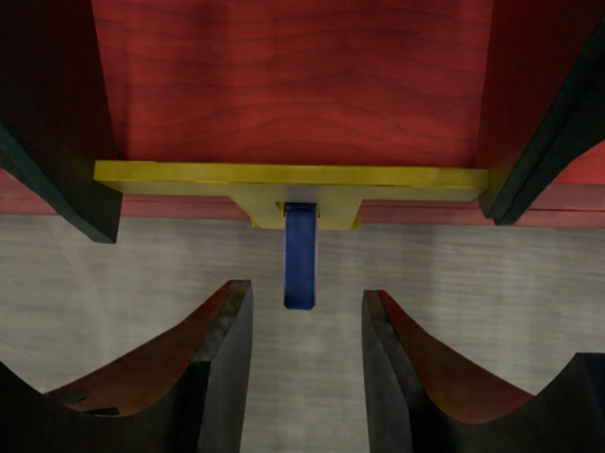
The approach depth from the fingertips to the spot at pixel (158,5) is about 4 cm.
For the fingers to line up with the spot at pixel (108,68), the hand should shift 4 cm left.
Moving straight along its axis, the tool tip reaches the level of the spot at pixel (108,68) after 3 cm.
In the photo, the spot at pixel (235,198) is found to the left of the gripper.
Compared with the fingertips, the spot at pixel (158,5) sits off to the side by 3 cm left.
